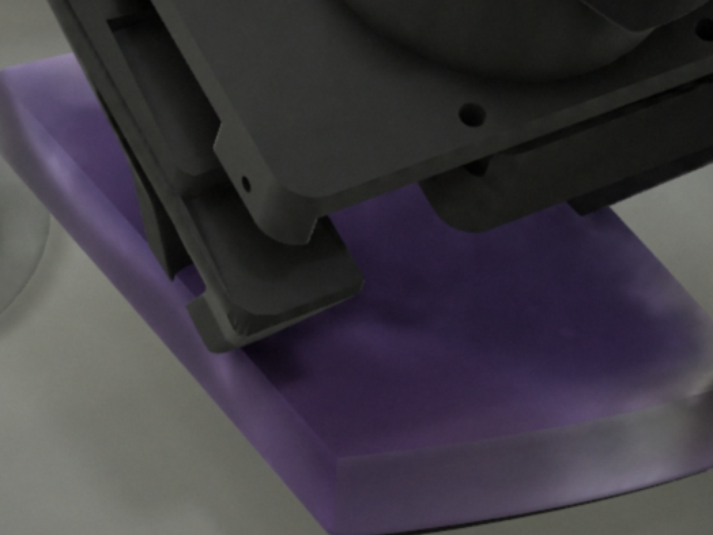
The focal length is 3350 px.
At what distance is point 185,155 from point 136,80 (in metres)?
0.014

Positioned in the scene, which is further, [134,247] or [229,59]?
[134,247]

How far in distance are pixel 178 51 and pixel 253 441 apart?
77mm

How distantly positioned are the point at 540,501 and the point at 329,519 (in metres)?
0.034

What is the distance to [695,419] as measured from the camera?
0.528 meters

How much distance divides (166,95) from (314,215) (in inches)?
1.49

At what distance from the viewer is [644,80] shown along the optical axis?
1.557ft

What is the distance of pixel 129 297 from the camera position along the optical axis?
0.559 meters

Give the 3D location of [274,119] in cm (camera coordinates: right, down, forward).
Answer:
(-1.1, -2.0, 45.8)

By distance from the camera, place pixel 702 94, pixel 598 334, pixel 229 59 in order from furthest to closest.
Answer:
pixel 598 334, pixel 702 94, pixel 229 59

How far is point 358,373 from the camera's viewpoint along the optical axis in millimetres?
525

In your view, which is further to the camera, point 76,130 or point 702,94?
point 76,130

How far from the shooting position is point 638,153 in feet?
1.629

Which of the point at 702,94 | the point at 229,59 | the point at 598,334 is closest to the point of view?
the point at 229,59

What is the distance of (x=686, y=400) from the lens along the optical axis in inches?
20.66

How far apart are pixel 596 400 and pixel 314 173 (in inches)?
3.42

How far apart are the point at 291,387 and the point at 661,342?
0.060 m

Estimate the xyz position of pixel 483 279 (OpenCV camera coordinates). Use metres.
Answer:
(0.021, 0.002, 0.542)

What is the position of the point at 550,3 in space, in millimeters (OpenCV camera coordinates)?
(26, -36, 453)

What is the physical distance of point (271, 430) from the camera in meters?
0.528

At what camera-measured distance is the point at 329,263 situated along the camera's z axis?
482 mm

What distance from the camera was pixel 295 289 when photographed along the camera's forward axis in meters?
0.479
